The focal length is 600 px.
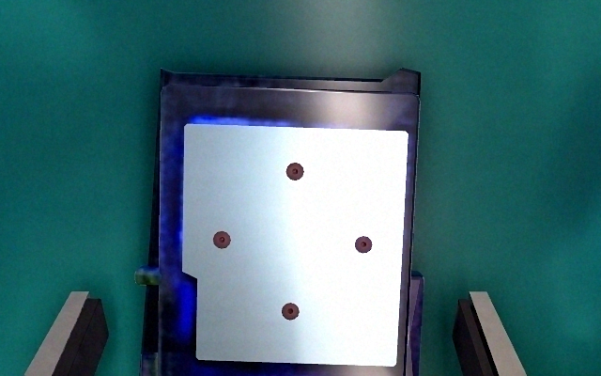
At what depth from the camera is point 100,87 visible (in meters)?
0.149

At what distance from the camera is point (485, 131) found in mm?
150

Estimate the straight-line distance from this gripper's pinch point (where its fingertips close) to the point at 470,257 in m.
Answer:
0.051

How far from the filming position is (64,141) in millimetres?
150

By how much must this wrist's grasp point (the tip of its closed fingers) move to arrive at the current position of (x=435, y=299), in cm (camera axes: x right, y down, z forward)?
(4.0, -0.2, 1.1)

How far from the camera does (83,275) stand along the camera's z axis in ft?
0.506

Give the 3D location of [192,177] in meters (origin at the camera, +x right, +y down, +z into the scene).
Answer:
(-0.025, -0.002, 0.137)

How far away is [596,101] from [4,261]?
0.154m

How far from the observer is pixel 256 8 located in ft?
0.482

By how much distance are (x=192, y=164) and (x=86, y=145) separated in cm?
3.2

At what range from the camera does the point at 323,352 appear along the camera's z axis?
0.464ft

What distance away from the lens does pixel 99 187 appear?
0.152m

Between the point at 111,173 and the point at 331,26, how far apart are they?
0.215 feet

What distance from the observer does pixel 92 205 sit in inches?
5.99

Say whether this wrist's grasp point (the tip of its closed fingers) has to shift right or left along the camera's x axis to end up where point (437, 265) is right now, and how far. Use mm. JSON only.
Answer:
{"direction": "right", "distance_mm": 40}

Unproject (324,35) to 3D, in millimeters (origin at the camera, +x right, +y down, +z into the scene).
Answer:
(6, -37, 147)

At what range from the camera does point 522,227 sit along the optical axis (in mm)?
153

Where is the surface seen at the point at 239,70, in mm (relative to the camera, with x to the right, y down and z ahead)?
(-15, -29, 148)

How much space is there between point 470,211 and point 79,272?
101mm

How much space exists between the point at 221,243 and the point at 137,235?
2.7 cm
